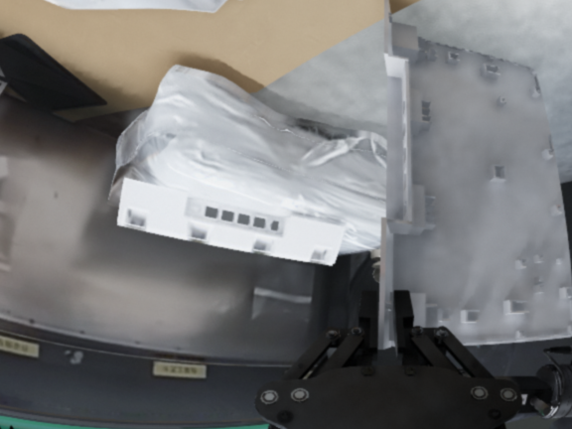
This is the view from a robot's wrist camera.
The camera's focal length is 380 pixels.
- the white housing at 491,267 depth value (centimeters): 20.1
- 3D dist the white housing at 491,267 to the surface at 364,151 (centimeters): 19.8
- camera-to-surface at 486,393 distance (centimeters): 10.3
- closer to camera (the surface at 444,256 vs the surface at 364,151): surface at 444,256
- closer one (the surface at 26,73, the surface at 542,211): surface at 542,211
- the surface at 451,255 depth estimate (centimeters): 20.3
